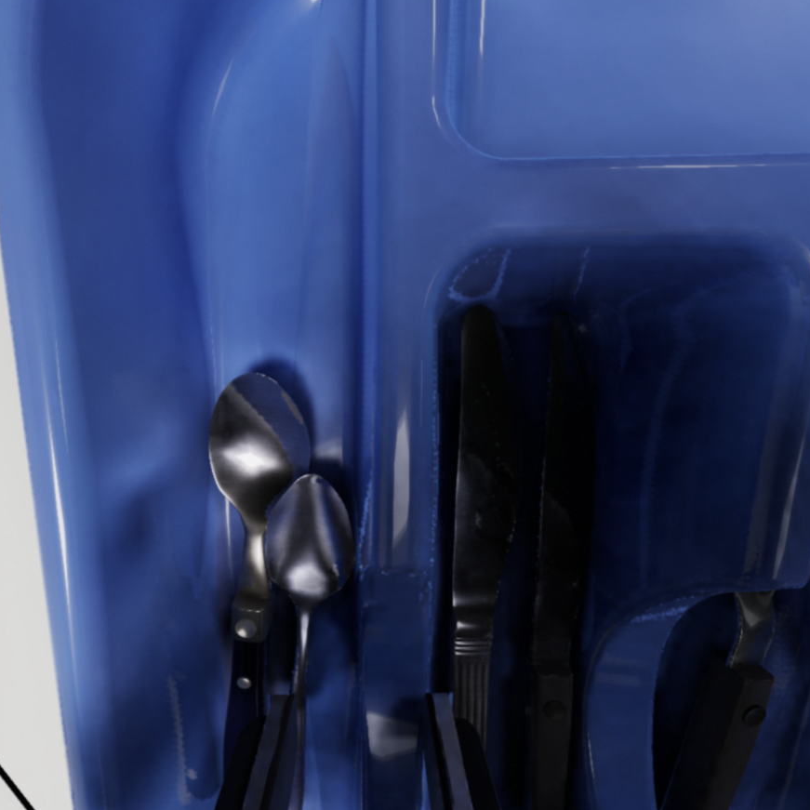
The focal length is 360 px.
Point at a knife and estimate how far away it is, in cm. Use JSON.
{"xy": [485, 530], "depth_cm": 10.4}
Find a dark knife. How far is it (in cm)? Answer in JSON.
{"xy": [561, 528], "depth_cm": 10.5}
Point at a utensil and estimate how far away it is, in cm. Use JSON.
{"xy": [707, 749], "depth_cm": 10.3}
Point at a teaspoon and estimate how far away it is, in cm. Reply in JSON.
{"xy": [258, 416], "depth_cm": 10.4}
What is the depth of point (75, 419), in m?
0.07
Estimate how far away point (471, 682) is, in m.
0.11
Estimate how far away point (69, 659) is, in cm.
7.3
